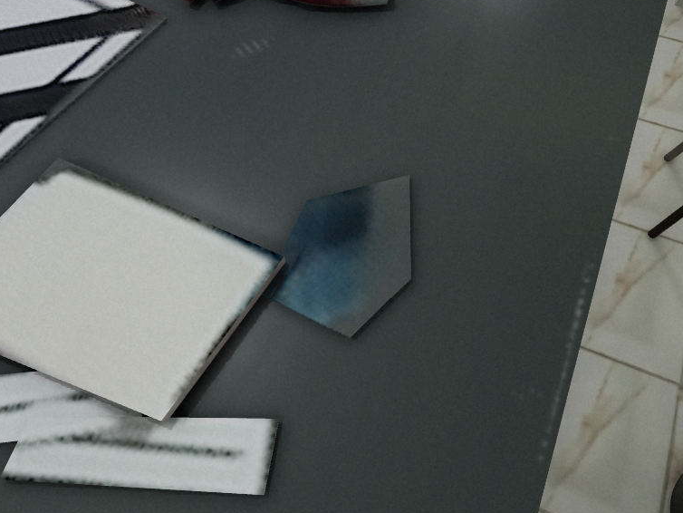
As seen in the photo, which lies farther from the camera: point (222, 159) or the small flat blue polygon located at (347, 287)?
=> point (222, 159)
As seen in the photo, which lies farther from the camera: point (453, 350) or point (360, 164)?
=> point (360, 164)
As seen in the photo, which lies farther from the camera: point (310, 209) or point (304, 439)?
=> point (310, 209)
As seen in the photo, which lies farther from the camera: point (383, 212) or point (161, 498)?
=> point (383, 212)
